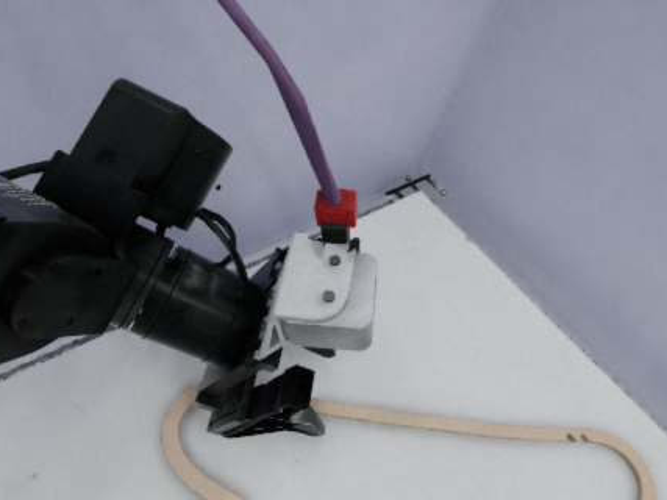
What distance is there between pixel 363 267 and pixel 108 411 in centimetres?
25.8

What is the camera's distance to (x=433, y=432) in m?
0.357

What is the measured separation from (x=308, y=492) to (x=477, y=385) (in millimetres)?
184

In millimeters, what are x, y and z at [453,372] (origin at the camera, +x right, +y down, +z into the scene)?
(116, 119, 394)

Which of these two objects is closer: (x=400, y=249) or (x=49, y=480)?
(x=49, y=480)

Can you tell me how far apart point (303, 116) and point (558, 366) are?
39.3 cm

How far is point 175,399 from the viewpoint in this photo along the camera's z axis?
1.072 feet

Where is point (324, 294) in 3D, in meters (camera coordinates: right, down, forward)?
(-0.004, 0.019, 0.177)

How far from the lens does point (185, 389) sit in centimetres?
34.0

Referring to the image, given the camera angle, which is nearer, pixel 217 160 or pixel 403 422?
pixel 217 160

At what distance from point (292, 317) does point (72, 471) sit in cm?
24.5

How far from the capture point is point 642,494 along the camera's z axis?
13.79 inches

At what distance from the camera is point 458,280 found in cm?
46.3

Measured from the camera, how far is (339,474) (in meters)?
0.324

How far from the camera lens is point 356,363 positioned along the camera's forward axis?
38.2cm

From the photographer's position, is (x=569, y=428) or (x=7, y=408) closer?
(x=7, y=408)

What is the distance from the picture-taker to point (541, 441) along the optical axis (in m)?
0.367
